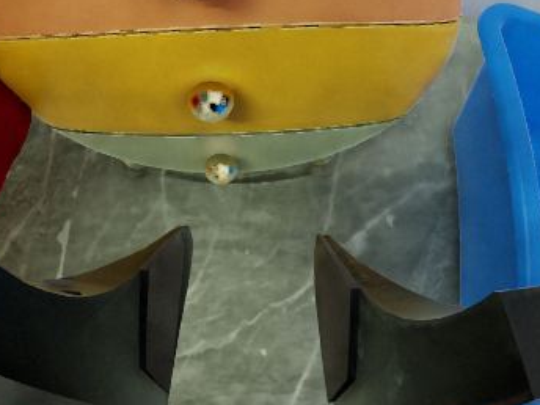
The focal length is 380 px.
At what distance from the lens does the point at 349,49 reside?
0.483 ft

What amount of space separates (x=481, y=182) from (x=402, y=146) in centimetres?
8.7

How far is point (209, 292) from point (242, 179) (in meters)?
0.093

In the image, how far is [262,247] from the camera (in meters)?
0.286

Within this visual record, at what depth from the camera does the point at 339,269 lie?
0.338 feet

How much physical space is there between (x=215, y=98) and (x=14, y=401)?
0.477ft

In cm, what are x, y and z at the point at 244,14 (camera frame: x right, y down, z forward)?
(-1.0, -6.7, 12.5)

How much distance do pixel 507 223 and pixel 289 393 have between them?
0.609 ft

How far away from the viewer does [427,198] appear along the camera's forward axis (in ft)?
0.995

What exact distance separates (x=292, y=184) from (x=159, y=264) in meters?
0.210

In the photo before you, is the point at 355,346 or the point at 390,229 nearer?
the point at 355,346

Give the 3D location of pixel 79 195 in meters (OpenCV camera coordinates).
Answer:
(-0.159, -0.001, 0.291)

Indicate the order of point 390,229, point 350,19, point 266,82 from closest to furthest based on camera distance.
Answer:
1. point 350,19
2. point 266,82
3. point 390,229

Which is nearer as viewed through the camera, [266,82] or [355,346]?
[355,346]

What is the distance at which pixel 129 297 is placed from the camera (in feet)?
0.273

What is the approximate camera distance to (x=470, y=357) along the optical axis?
1.54 inches

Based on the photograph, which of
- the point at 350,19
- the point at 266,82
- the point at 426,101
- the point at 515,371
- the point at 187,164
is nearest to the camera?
the point at 515,371

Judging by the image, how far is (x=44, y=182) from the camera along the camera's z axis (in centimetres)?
29.3

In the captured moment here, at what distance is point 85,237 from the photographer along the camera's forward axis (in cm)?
28.1

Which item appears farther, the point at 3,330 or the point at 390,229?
the point at 390,229

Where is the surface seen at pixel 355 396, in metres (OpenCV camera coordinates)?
(0.022, 0.052, 0.090)

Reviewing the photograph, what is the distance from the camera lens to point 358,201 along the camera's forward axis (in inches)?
11.83

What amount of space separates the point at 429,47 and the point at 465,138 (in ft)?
0.522
